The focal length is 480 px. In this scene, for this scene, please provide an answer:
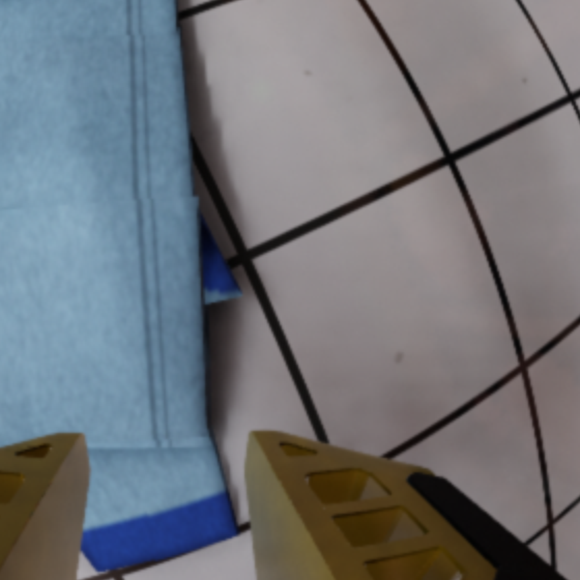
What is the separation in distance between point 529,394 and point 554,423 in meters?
0.027

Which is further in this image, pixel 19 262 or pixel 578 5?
pixel 578 5

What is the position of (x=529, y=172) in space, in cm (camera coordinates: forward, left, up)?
(20.7, -11.8, 5.2)

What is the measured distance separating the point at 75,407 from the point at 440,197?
0.163m

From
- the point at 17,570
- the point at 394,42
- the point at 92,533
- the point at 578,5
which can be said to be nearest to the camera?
the point at 17,570

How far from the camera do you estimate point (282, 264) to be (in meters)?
0.178

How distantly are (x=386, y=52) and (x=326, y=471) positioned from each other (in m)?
0.177

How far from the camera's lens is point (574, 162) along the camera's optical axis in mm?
216

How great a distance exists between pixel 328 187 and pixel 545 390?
0.147m

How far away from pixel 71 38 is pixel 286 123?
89mm

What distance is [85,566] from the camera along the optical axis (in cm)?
16.2

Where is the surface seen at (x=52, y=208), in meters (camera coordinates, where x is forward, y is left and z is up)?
(0.132, 0.073, 0.025)

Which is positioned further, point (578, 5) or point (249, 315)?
point (578, 5)

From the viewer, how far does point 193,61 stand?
16.8 cm

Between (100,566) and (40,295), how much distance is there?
0.114 m

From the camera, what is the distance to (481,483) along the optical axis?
0.671ft

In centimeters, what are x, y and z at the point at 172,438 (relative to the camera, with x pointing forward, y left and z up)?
(15.7, 3.9, -5.2)

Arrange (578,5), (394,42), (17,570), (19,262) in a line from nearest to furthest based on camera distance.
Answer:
(17,570), (19,262), (394,42), (578,5)

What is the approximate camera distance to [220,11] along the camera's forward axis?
6.72 inches

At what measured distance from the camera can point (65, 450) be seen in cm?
7.2

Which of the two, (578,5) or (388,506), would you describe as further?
(578,5)

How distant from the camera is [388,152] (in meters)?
0.188

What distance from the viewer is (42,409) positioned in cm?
14.1
